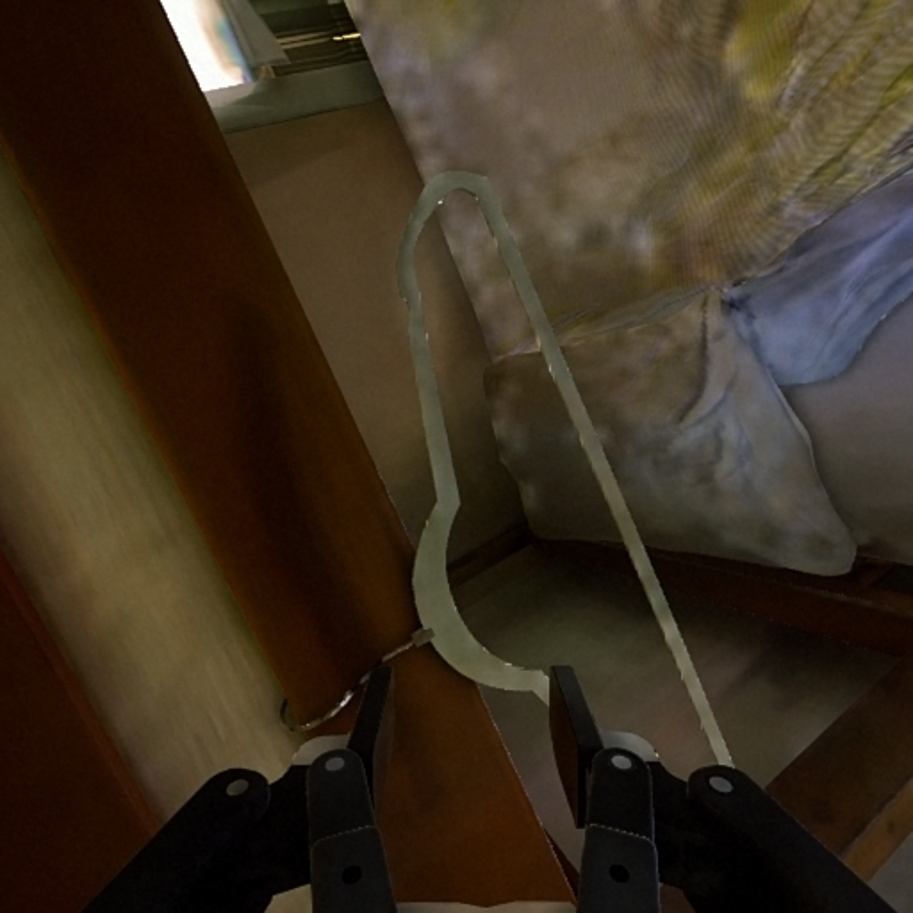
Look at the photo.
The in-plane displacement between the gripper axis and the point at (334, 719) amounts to 3 inches left and 3 inches down.
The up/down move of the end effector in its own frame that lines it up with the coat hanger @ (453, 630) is 2 inches down.
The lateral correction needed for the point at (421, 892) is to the left.
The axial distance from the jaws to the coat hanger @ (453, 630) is 5 inches.
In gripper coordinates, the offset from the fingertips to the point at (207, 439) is 5 inches left, 3 inches up and 4 inches forward.
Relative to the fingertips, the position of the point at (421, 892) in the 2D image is lower.
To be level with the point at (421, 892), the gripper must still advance 4 inches.
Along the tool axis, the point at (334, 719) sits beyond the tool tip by 4 inches.
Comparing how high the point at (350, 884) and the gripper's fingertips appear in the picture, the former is lower.
